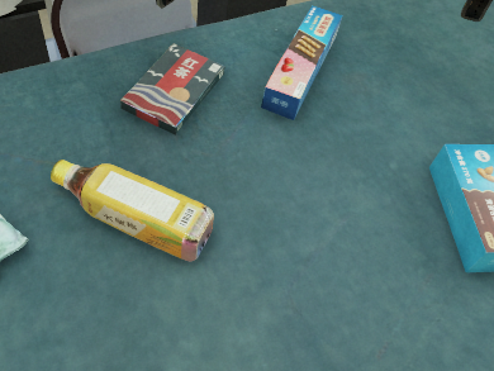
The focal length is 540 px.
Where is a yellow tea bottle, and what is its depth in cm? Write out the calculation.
Pixel: (108, 182)
Edge pixels: (66, 174), (207, 238)
Size in the image = √((207 - 66)² + (238 - 174)²) = 155 px
Real size ≈ 19.3 cm
Depth = focal length · real size / size in the image = 540 · 19.3 / 155 = 67.2 cm
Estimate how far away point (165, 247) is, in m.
0.646
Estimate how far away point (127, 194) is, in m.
0.643
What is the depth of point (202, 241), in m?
0.657
